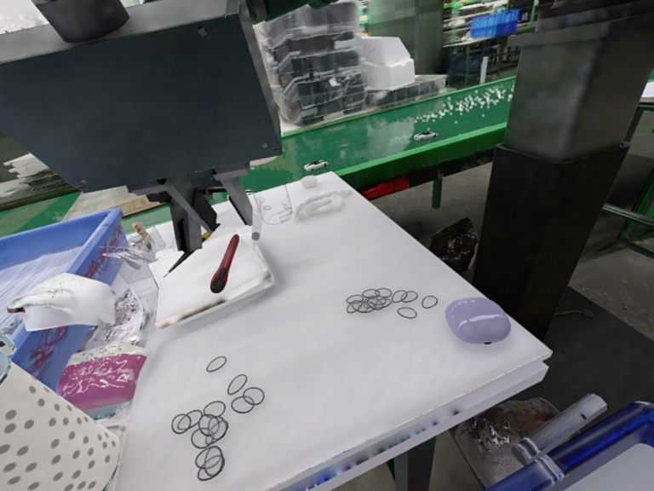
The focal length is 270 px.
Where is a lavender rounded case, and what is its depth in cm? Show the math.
Position in the image: (478, 319)
Edges: (477, 297), (477, 344)
Size in pixels = 344 - 297 = 47 px
Actual size ≈ 4.8 cm
Distance from the camera = focal length * actual size / size in pixels = 270 * 4.8 / 47 = 27.6 cm
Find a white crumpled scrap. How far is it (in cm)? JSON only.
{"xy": [70, 295], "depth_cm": 33.7}
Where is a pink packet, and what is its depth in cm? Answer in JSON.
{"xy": [101, 387], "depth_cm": 27.9}
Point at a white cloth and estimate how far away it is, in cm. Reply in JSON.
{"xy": [326, 201], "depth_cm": 53.5}
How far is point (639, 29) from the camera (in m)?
0.326
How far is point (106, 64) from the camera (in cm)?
13.6
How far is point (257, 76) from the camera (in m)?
0.151
